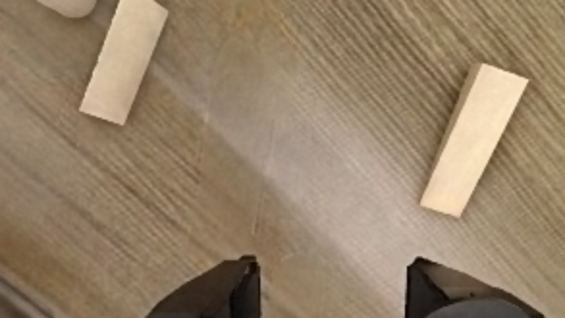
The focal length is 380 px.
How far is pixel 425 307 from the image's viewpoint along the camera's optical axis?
9.4 centimetres

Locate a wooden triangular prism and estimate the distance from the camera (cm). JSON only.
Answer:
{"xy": [120, 93], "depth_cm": 25.0}

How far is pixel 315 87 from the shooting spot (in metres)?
0.25

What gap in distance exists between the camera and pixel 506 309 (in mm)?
62

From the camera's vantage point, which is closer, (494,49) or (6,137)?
(494,49)

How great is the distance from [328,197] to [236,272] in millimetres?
149

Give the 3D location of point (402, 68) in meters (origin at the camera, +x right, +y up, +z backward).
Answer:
(0.076, 0.053, -0.243)

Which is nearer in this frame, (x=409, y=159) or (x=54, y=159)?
(x=409, y=159)

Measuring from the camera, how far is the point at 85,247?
0.862ft

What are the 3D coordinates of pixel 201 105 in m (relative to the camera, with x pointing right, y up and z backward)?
(-0.049, 0.030, -0.255)

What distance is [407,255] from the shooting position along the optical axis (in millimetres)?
243

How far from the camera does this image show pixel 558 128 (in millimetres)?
234

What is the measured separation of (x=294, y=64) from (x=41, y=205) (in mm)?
189

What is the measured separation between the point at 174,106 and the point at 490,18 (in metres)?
0.20

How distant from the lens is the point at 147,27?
249mm

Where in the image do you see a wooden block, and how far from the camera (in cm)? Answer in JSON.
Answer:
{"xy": [481, 122], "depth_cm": 22.4}

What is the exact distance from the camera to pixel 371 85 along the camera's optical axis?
0.804ft

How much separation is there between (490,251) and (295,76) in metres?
0.17
